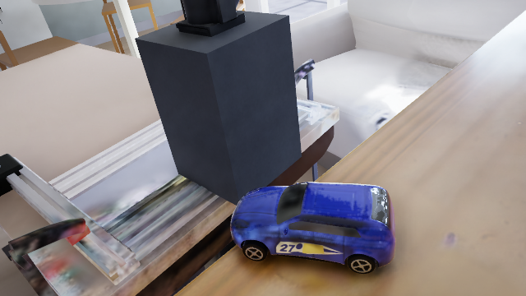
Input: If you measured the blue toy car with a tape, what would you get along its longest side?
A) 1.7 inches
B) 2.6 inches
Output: B
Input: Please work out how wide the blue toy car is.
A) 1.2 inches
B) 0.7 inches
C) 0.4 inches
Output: A
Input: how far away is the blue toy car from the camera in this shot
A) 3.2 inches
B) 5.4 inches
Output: B
